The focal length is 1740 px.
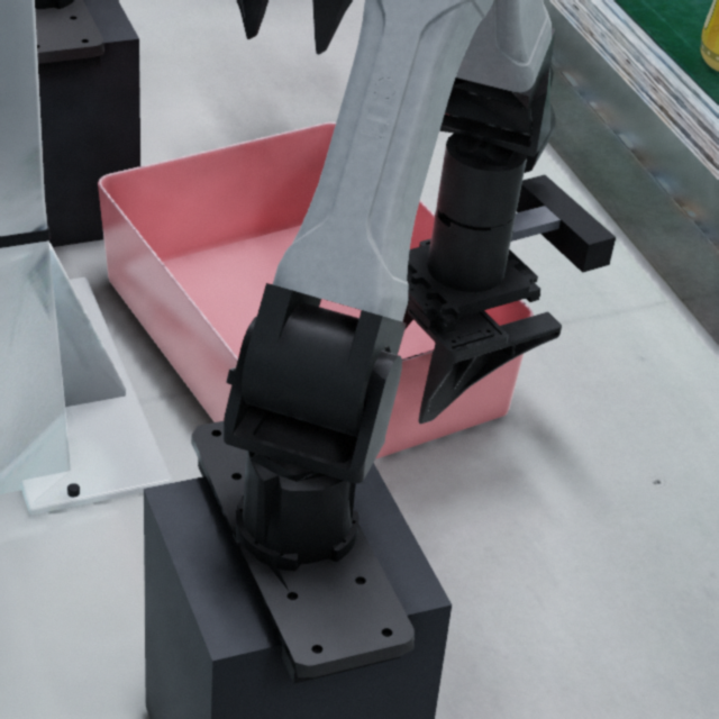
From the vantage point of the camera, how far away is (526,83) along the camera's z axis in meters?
1.12

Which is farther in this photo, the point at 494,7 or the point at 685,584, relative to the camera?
the point at 685,584

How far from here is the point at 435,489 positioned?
52.88 inches

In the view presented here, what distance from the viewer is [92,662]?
1.19 metres

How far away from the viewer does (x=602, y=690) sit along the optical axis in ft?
3.93

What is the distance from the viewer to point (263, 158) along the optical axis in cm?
154.0

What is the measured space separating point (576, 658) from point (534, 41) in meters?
0.43

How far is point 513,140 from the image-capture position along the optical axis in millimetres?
1182

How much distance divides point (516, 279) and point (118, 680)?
1.319 feet

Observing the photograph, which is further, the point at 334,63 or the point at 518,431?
the point at 334,63

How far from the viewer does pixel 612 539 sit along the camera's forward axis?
4.310 feet

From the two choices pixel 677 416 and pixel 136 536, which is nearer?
pixel 136 536

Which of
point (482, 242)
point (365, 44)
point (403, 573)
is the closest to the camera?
point (365, 44)

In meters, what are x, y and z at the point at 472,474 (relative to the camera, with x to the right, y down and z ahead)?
(0.088, 0.090, 1.359)

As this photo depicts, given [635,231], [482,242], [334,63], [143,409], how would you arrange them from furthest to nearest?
[334,63] → [635,231] → [143,409] → [482,242]

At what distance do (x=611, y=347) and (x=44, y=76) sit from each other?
53.1 centimetres

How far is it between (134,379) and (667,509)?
17.32 inches

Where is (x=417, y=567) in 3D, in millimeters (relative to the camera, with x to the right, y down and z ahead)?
(33, 119, 997)

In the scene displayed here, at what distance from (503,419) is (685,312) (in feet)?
0.77

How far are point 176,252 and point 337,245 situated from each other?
649 mm

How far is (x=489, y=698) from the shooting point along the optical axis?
1.19 metres

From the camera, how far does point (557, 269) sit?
1.58 m

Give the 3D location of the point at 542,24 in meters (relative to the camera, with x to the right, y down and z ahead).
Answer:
(0.118, -0.217, 1.124)
